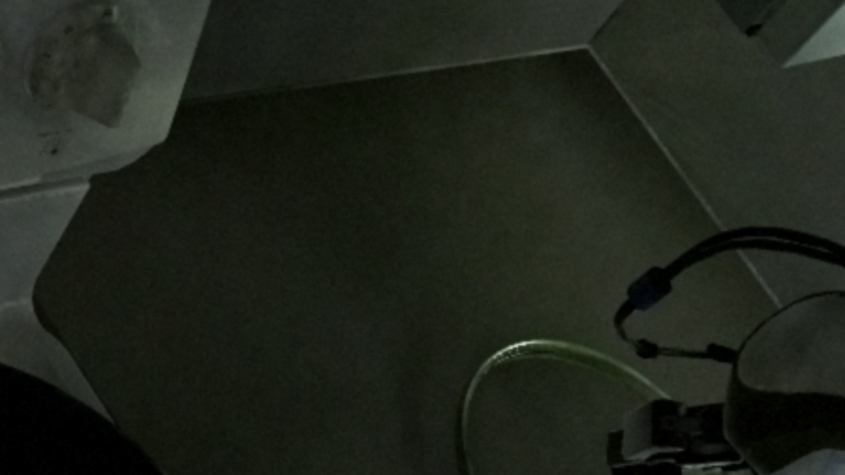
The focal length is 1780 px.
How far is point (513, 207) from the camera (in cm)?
127.1
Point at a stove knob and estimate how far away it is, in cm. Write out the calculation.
Pixel: (102, 77)
Opposite edges: (34, 39), (138, 76)
Size in the image = √((138 - 34)² + (76 - 39)²) = 110 px
Actual size ≈ 4.4 cm
Distance from the camera = focal length × actual size / size in the image = 1780 × 4.4 / 110 = 71.2 cm
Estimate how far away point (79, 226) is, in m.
1.010
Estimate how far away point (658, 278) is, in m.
0.875
